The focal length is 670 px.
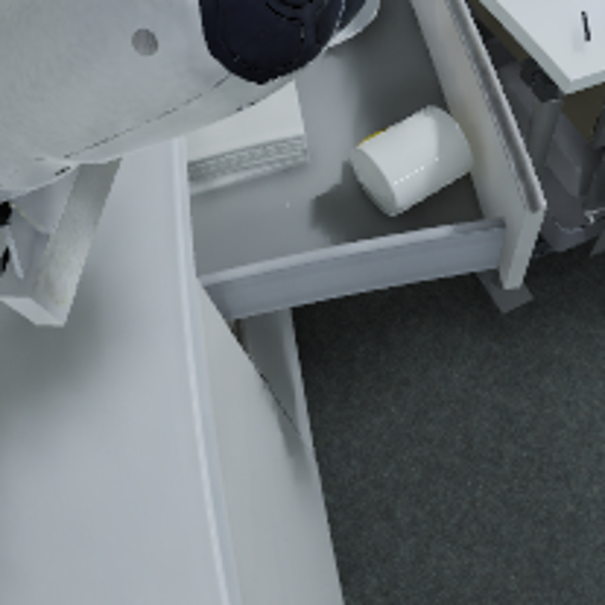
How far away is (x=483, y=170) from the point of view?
0.654 meters

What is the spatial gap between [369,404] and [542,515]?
409 millimetres

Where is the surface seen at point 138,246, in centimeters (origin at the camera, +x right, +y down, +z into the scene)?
(-12.1, -4.4, 49.1)

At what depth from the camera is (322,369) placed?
4.544 ft

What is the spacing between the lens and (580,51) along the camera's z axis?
0.718 m

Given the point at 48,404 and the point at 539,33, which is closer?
the point at 48,404

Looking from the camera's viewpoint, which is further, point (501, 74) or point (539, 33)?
point (501, 74)

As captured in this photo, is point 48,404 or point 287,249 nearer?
point 48,404

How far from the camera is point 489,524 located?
1.196 m

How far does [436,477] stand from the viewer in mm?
1252

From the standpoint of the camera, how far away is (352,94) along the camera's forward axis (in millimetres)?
786

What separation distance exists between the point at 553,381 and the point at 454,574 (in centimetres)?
44.4

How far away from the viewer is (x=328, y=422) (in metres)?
1.334

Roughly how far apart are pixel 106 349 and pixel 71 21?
321 mm

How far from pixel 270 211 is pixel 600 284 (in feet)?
3.092

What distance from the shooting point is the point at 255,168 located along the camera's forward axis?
740mm

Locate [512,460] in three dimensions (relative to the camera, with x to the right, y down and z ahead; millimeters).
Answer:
(411, 304, 1243)
